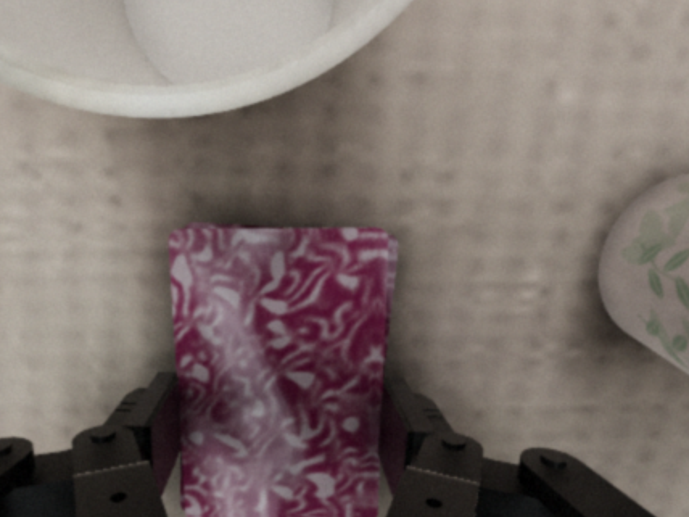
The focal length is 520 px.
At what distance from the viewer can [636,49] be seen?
0.486 feet

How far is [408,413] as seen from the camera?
0.123 metres

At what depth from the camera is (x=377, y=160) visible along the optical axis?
0.474 feet

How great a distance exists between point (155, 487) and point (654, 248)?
0.404 feet

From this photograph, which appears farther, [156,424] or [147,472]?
[156,424]

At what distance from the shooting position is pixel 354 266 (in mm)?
137

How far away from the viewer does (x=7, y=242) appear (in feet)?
0.445

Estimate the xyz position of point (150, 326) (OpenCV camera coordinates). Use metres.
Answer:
(-0.057, 0.020, 0.144)

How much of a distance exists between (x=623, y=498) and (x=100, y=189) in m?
0.138

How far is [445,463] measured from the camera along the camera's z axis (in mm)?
99

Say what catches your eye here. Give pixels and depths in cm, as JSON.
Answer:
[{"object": "magenta cards", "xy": [308, 448], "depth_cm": 14.2}]

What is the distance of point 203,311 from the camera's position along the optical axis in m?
0.134

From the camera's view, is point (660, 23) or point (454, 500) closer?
point (454, 500)

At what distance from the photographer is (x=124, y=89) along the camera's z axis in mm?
52

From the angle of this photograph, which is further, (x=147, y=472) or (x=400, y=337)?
(x=400, y=337)

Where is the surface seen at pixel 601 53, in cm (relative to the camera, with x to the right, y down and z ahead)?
(6.5, -5.1, 14.7)

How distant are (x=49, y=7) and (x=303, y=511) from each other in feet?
0.444
